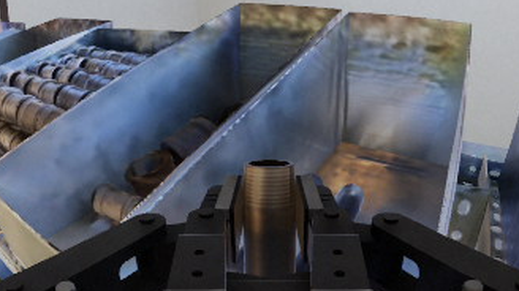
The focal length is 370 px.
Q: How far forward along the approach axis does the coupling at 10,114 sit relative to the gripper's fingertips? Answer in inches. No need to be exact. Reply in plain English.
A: 6 inches in the pointing direction.
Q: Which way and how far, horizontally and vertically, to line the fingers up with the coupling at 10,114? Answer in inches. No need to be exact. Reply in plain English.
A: Translate 10 inches to the left and 0 inches up.
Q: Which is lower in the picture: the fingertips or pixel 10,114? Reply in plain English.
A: In the picture, the fingertips appear lower than pixel 10,114.
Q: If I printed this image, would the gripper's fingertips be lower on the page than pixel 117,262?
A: No.
